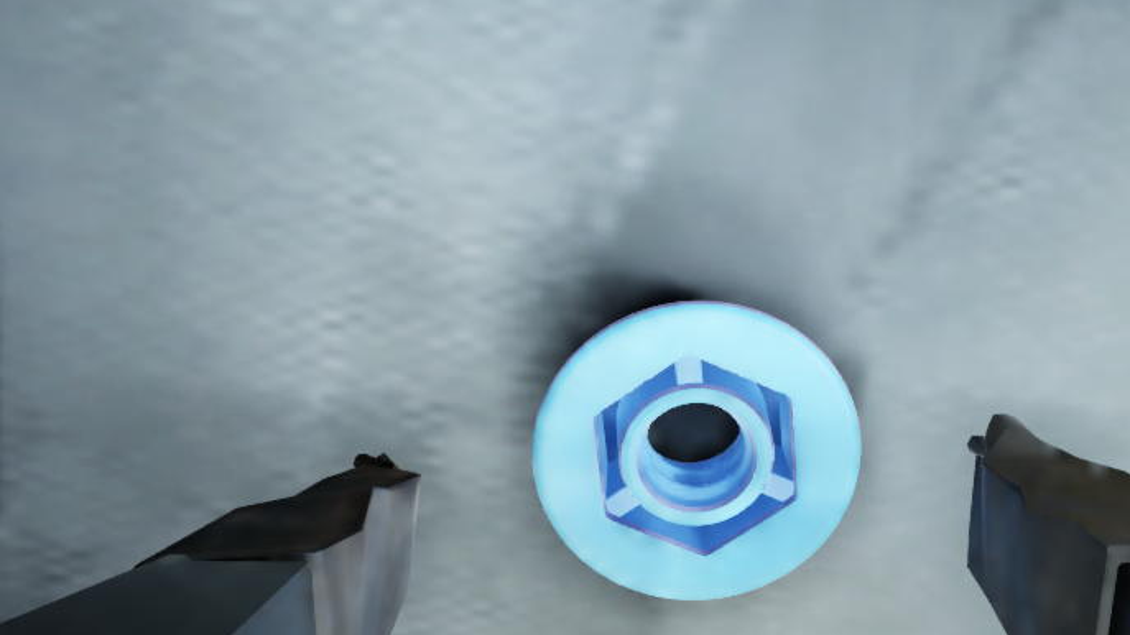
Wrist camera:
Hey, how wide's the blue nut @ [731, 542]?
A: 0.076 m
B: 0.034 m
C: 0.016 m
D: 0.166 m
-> B
